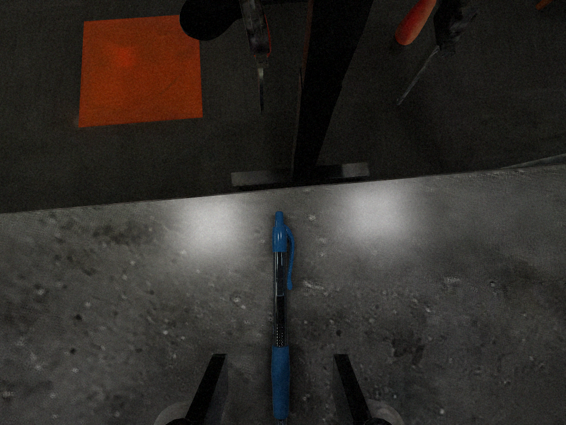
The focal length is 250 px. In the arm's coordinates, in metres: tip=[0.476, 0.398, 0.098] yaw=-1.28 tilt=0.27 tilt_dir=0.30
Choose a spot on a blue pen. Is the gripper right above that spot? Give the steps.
Blue pen: pixel (280, 369)
Where the gripper would land: (280, 345)
Gap right in the image ≈ -0.001 m
Gap up in the image ≈ -0.012 m
Image right, in the arm's axes = (cos(yaw), sin(yaw)) = (cos(-1.28), sin(-1.28)) = (0.287, -0.958)
Image up, in the arm's axes = (-sin(yaw), cos(yaw)) = (0.958, 0.287)
Move = gap right × image right + gap up × image up = -0.001 × (0.287, -0.958) + (-0.012) × (0.958, 0.287) = (-0.012, -0.002) m
Target = tip + move = (0.476, 0.398) + (-0.012, -0.002) = (0.464, 0.396) m
Distance to move = √((-0.012)² + (-0.002)²) = 0.012 m
Lined up (within 0.02 m)? 0.012 < 0.02, so yes
